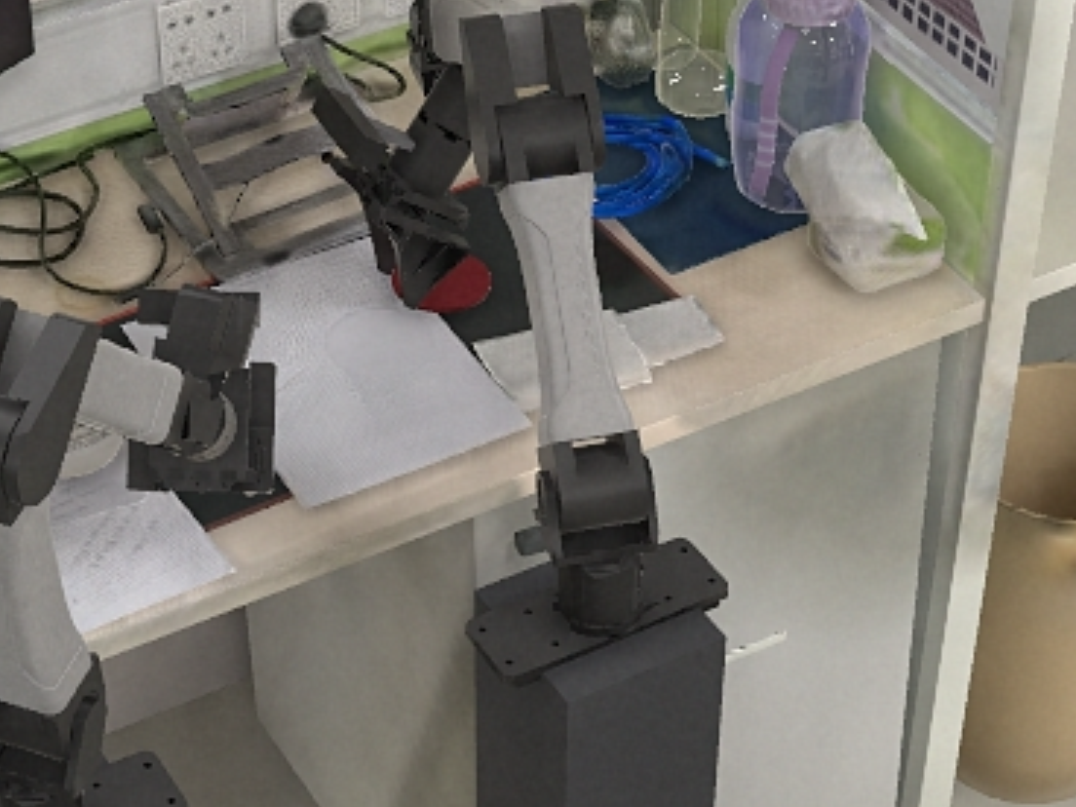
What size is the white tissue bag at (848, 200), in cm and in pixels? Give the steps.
Real span ≈ 15.8 cm
Edges: (796, 137), (913, 277)
Apparent span = √((913 − 796)² + (277 − 137)²) = 182 px
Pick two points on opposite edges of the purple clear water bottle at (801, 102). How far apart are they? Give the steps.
Real span ≈ 11.2 cm
Edges: (734, 94), (862, 110)
Apparent span = √((862 − 734)² + (110 − 94)²) = 129 px
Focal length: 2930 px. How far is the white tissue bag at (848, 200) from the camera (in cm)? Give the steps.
Depth = focal length × real span ÷ apparent span = 2930 × 15.8 ÷ 182 = 254.4 cm
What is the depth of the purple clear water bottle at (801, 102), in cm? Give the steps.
Depth = focal length × real span ÷ apparent span = 2930 × 11.2 ÷ 129 = 254.4 cm
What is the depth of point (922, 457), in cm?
262.8
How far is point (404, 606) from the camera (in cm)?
261.2
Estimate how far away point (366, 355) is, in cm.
246.8
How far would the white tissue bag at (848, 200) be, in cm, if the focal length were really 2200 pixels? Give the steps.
Depth = focal length × real span ÷ apparent span = 2200 × 15.8 ÷ 182 = 191.0 cm
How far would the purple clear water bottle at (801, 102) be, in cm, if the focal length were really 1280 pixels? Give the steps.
Depth = focal length × real span ÷ apparent span = 1280 × 11.2 ÷ 129 = 111.1 cm
